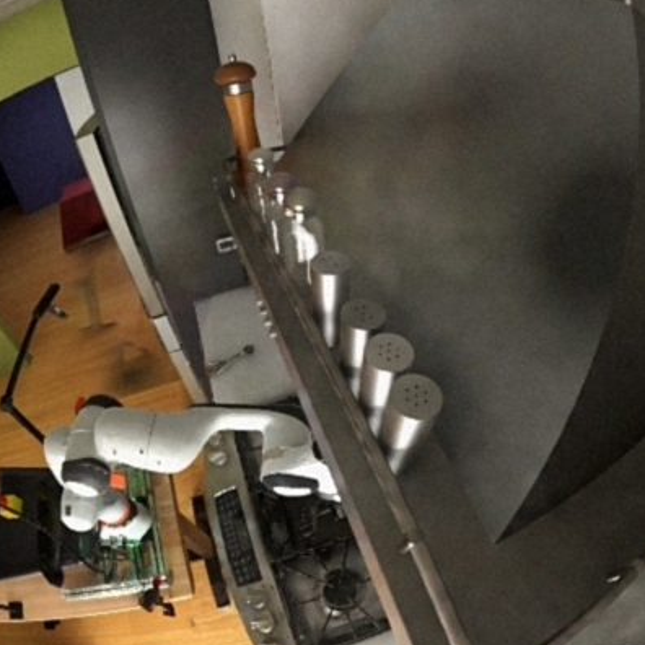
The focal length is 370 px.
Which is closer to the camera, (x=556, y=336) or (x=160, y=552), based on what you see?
(x=556, y=336)

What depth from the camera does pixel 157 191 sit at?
1214mm

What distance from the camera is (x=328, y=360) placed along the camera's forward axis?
0.273 metres

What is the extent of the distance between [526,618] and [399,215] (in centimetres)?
33.1

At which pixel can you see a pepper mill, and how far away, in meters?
[241, 121], 0.517 meters

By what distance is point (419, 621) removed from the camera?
170 mm

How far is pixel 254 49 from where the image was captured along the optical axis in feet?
2.046

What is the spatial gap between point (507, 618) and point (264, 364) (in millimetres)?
1228

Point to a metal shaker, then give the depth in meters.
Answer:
(412, 403), 0.193 meters

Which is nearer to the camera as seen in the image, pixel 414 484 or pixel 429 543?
pixel 429 543

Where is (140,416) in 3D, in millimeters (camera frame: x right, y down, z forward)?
(-313, 161, 574)

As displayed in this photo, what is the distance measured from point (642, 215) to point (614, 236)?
0.031m

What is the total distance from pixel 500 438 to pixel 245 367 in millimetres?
1192

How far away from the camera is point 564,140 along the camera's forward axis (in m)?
0.193

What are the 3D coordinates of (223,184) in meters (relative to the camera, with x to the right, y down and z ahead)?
(-0.163, -0.239, 0.591)

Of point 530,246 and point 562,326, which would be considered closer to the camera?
point 562,326

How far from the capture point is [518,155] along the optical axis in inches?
8.80

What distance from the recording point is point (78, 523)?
69.0 centimetres

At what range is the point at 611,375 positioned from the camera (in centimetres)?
19.0
